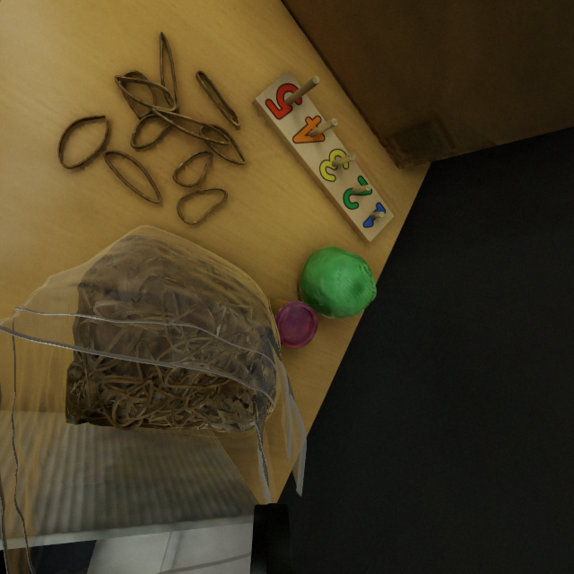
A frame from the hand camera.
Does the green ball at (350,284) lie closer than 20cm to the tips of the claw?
no

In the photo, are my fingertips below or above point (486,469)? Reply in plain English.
The fingertips appear below point (486,469) in the photo.

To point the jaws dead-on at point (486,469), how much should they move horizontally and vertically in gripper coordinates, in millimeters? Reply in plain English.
The alignment correction needed for point (486,469) in the gripper frame is 192mm right and 104mm down.

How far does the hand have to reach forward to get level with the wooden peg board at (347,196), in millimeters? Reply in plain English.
Along the tool axis, the wooden peg board at (347,196) sits beyond the tool tip by 307mm.

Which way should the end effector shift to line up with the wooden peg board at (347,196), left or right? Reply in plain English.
Relative to the gripper, the wooden peg board at (347,196) is on the right.

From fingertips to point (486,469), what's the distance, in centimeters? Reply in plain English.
From the end effector fingertips to point (486,469) it is 27cm.

